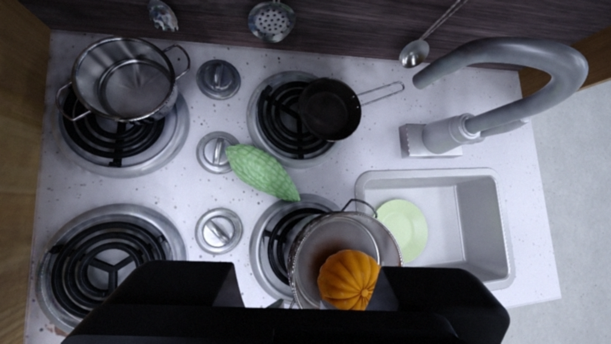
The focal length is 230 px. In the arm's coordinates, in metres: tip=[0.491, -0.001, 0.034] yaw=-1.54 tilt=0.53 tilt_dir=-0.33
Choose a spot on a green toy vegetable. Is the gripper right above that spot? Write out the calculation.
Green toy vegetable: at (247, 168)
Where the gripper would land: (295, 290)
Gap right in the picture ≈ -0.041 m
Gap up in the picture ≈ 0.096 m
Picture right, in the arm's axes = (cos(yaw), sin(yaw)) = (cos(-1.54), sin(-1.54)) = (0.031, -1.000)
Picture up, in the arm's axes = (-sin(yaw), cos(yaw)) = (1.000, 0.031)
Move = gap right · picture right + gap up · picture up = -0.041 · (0.031, -1.000) + 0.096 · (1.000, 0.031) = (0.095, 0.044) m
Goal = tip + move = (0.491, -0.001) + (0.095, 0.044) = (0.586, 0.043) m
Length of the move = √(0.095² + 0.044²) = 0.105 m
Lined up (within 0.02 m)? 0.105 ≥ 0.02, so no
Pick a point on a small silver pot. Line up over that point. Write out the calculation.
Small silver pot: at (102, 69)
Where the gripper would land: (295, 290)
Gap right in the picture ≈ -0.191 m
Gap up in the picture ≈ 0.191 m
Picture right, in the arm's axes = (cos(yaw), sin(yaw)) = (cos(-1.54), sin(-1.54)) = (0.031, -1.000)
Picture up, in the arm's axes = (-sin(yaw), cos(yaw)) = (1.000, 0.031)
Move = gap right · picture right + gap up · picture up = -0.191 · (0.031, -1.000) + 0.191 · (1.000, 0.031) = (0.185, 0.197) m
Goal = tip + move = (0.491, -0.001) + (0.185, 0.197) = (0.676, 0.196) m
Length of the move = √(0.185² + 0.197²) = 0.270 m
Lined up before moving (within 0.02 m)? 0.270 ≥ 0.02, so no
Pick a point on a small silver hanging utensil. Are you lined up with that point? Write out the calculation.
Small silver hanging utensil: at (164, 21)
Where the gripper would land: (295, 290)
Gap right in the picture ≈ -0.132 m
Gap up in the picture ≈ 0.241 m
Picture right, in the arm's axes = (cos(yaw), sin(yaw)) = (cos(-1.54), sin(-1.54)) = (0.031, -1.000)
Picture up, in the arm's axes = (-sin(yaw), cos(yaw)) = (1.000, 0.031)
Move = gap right · picture right + gap up · picture up = -0.132 · (0.031, -1.000) + 0.241 · (1.000, 0.031) = (0.237, 0.139) m
Goal = tip + move = (0.491, -0.001) + (0.237, 0.139) = (0.728, 0.138) m
Length of the move = √(0.237² + 0.139²) = 0.275 m
Lined up (within 0.02 m)? 0.275 ≥ 0.02, so no
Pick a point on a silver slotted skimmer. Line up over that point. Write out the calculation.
Silver slotted skimmer: at (290, 14)
Where the gripper would land: (295, 290)
Gap right in the picture ≈ -0.008 m
Gap up in the picture ≈ 0.248 m
Picture right, in the arm's axes = (cos(yaw), sin(yaw)) = (cos(-1.54), sin(-1.54)) = (0.031, -1.000)
Picture up, in the arm's axes = (-sin(yaw), cos(yaw)) = (1.000, 0.031)
Move = gap right · picture right + gap up · picture up = -0.008 · (0.031, -1.000) + 0.248 · (1.000, 0.031) = (0.248, 0.016) m
Goal = tip + move = (0.491, -0.001) + (0.248, 0.016) = (0.739, 0.015) m
Length of the move = √(0.248² + 0.016²) = 0.249 m
Lined up before moving (within 0.02 m)? 0.249 ≥ 0.02, so no
